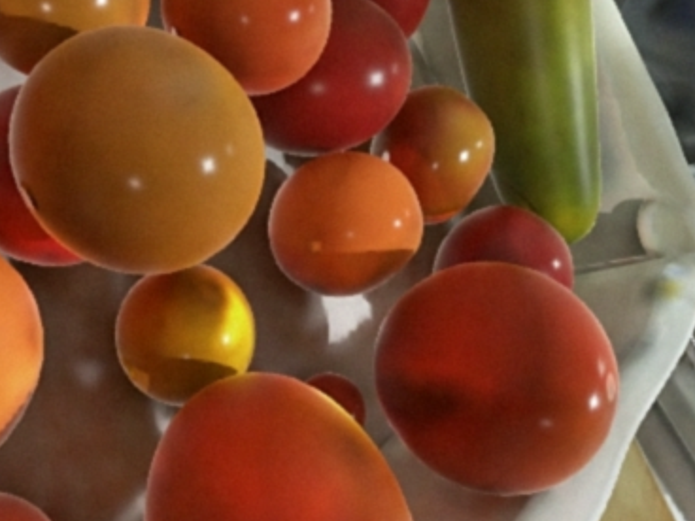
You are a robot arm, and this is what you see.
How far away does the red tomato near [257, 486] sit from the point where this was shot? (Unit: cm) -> 13.6 centimetres.
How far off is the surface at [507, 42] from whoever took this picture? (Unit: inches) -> 11.5 inches.
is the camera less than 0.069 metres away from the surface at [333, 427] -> No.
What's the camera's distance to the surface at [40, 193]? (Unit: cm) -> 11.7 centimetres.
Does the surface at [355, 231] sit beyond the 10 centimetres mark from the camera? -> Yes.
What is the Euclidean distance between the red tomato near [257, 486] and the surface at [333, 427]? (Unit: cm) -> 2.7 centimetres.
